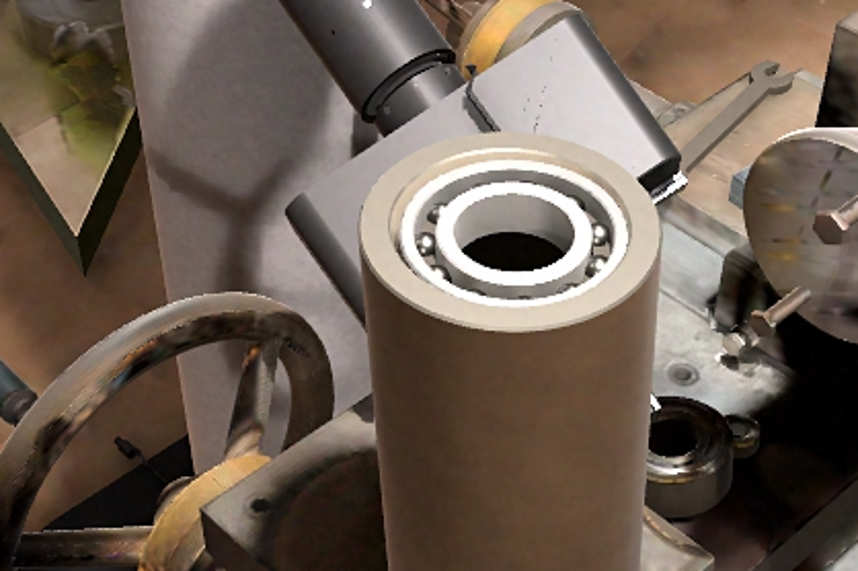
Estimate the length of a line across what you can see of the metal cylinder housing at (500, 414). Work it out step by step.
True size ≈ 8.8 cm
Edge pixels: (375, 426), (650, 401)
Apparent size = sqrt((650 - 375)^2 + (426 - 401)^2) = 276 px
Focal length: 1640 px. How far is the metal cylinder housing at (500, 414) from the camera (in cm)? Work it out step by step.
Depth = focal length * true size / apparent size = 1640 * 8.8 / 276 = 52.3 cm
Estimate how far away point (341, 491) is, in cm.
66.9
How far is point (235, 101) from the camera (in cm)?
95.8
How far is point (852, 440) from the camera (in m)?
0.686
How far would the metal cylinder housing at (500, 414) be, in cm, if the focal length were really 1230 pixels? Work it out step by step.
Depth = focal length * true size / apparent size = 1230 * 8.8 / 276 = 39.2 cm
